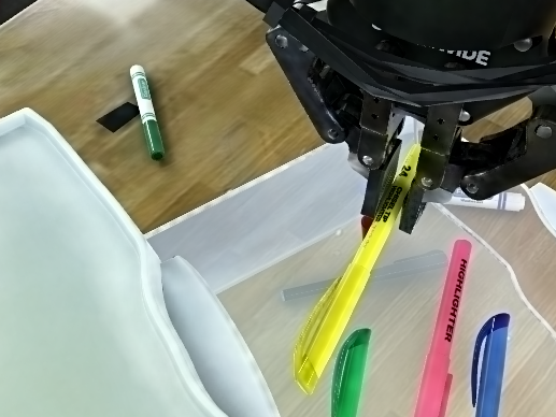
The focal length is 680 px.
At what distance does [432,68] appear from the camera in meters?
0.18

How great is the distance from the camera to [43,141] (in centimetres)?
27.9

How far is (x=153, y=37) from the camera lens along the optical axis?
2.626 ft

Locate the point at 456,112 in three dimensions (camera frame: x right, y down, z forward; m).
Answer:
(0.065, -0.035, 0.252)

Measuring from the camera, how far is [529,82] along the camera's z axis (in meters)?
0.18

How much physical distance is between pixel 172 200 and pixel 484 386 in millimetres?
379

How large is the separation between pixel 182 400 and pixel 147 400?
1.1 cm

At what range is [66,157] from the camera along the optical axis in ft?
0.89

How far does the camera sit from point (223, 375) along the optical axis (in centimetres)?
21.3

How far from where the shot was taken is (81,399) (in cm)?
20.7

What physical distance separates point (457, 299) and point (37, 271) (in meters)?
0.23

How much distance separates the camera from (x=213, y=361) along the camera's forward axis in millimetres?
216

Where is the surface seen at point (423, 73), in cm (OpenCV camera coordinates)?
(3.8, -3.5, 18.0)

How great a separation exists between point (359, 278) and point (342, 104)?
0.08m
